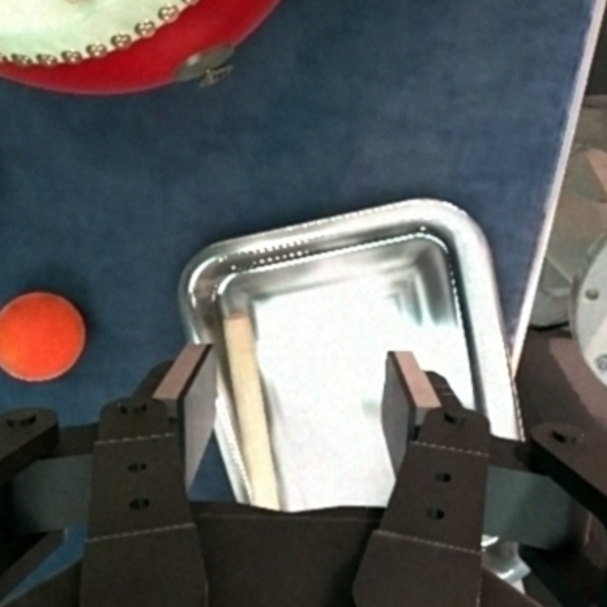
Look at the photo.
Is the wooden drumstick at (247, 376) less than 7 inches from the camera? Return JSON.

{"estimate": false}

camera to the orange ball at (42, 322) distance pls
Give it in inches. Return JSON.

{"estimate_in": 14.4}

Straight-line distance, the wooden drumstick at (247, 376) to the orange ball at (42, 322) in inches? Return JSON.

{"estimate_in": 4.9}

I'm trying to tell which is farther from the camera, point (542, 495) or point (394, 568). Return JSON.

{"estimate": "point (542, 495)"}

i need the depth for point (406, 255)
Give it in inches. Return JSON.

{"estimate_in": 14.3}

